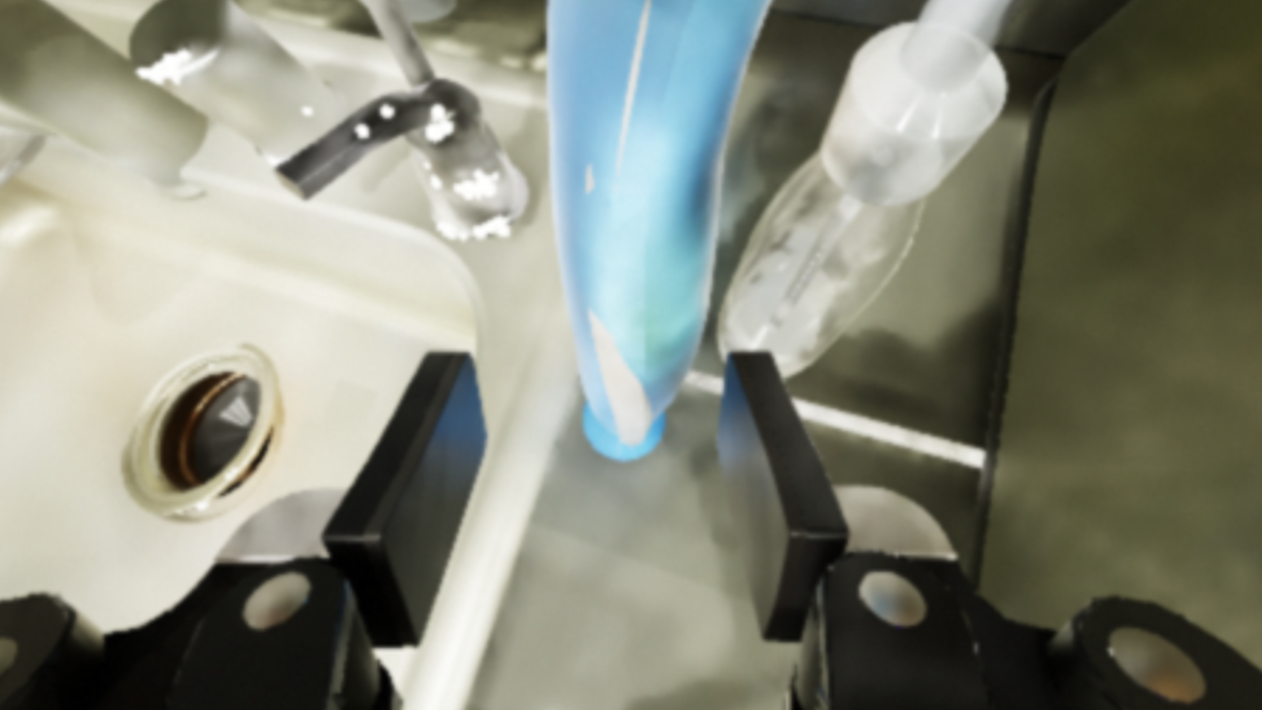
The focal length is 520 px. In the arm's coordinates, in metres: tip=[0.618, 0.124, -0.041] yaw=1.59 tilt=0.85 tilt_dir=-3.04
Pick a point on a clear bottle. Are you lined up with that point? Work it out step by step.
Clear bottle: at (854, 218)
Going straight down, the gripper lands at: (611, 396)
Offset right in the picture ≈ 0.047 m
Offset up in the picture ≈ 0.029 m
Picture right, in the arm's axes = (cos(yaw), sin(yaw)) = (cos(1.59), sin(1.59)) = (-0.019, 1.000)
Picture up, in the arm's axes = (-sin(yaw), cos(yaw)) = (-1.000, -0.019)
Move = offset right · picture right + offset up · picture up = 0.047 · (-0.019, 1.000) + 0.029 · (-1.000, -0.019) = (-0.030, 0.046) m
Target = tip + move = (0.618, 0.124) + (-0.030, 0.046) = (0.588, 0.170) m
Distance to move = √((-0.030)² + 0.046²) = 0.055 m
Lined up (within 0.02 m)? 0.055 ≥ 0.02, so no
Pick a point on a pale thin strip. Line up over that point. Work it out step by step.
Pale thin strip: at (843, 418)
Going straight down, the gripper lands at: (611, 396)
Offset right in the picture ≈ 0.074 m
Offset up in the picture ≈ 0.006 m (as if seen from straight overhead; perspective puts the point's pixel below the landing spot)
Picture right, in the arm's axes = (cos(yaw), sin(yaw)) = (cos(1.59), sin(1.59)) = (-0.019, 1.000)
Picture up, in the arm's axes = (-sin(yaw), cos(yaw)) = (-1.000, -0.019)
Move = offset right · picture right + offset up · picture up = 0.074 · (-0.019, 1.000) + 0.006 · (-1.000, -0.019) = (-0.007, 0.074) m
Target = tip + move = (0.618, 0.124) + (-0.007, 0.074) = (0.611, 0.198) m
Distance to move = √((-0.007)² + 0.074²) = 0.074 m
Lined up before moving (within 0.02 m)? 0.074 ≥ 0.02, so no
